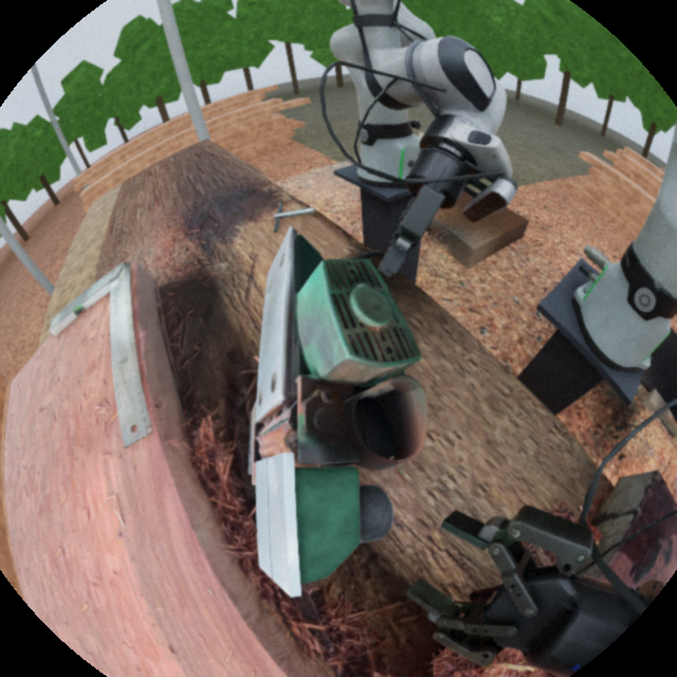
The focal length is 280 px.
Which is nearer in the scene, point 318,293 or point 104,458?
point 318,293

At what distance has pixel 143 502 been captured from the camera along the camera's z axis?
0.196m

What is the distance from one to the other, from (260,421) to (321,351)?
108 mm

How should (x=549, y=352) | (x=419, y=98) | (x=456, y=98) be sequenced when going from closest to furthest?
(x=456, y=98), (x=419, y=98), (x=549, y=352)

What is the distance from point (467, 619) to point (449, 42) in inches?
21.78

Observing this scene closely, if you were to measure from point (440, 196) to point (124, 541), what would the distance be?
1.597 ft

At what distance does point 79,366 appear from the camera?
0.300 meters

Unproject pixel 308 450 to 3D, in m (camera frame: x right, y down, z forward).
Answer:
(-0.020, 0.072, 0.173)

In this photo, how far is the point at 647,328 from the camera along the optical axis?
0.213 m

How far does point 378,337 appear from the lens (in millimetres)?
192

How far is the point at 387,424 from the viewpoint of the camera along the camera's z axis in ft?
0.729

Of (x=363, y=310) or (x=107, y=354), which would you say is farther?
(x=107, y=354)

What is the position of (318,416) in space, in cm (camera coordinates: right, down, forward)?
(-1.3, 5.2, 18.2)

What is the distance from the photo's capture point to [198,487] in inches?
9.41

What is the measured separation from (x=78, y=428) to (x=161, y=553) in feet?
0.675

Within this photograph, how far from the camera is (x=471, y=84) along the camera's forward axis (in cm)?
21.0

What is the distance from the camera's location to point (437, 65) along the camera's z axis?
7.94 inches
